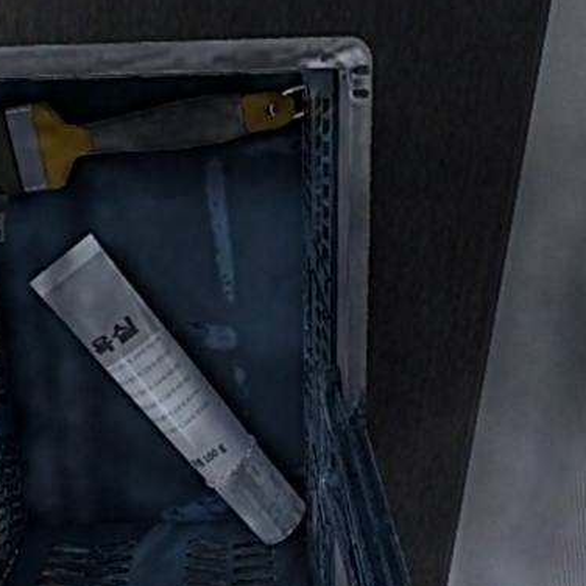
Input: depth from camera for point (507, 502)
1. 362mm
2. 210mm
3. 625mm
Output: 1. 362mm
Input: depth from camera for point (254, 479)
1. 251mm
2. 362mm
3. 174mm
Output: 2. 362mm
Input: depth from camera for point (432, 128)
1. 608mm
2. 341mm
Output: 2. 341mm
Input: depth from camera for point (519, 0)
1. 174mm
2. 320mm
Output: 2. 320mm
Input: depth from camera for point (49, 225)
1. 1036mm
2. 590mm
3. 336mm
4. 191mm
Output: 3. 336mm
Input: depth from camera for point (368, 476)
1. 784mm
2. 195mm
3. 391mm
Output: 2. 195mm
